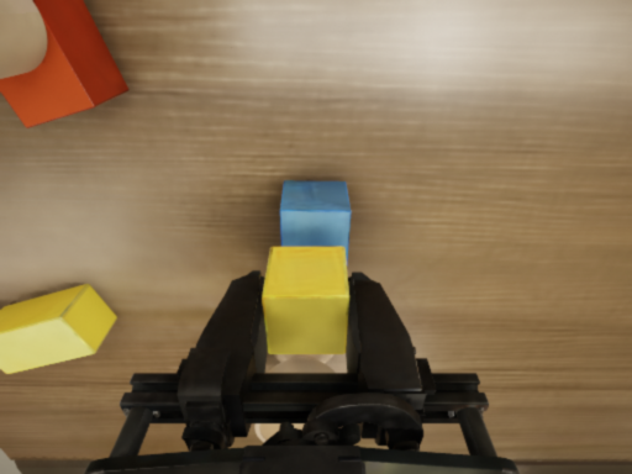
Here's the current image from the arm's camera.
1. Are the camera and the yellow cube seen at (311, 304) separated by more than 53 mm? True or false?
true
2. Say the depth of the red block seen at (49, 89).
126 mm
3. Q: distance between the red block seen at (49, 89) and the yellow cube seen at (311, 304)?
116 mm
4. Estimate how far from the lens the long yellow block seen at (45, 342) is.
197 mm
